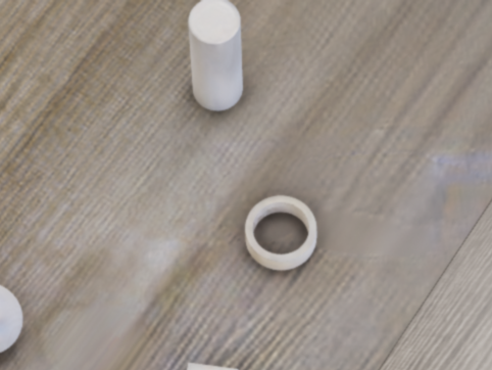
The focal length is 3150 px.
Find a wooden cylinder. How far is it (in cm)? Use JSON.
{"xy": [213, 79], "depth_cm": 183.3}
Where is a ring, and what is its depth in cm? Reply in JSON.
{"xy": [303, 213], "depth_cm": 183.0}
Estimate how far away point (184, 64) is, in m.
1.887
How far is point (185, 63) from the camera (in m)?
1.887
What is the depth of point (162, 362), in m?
1.821
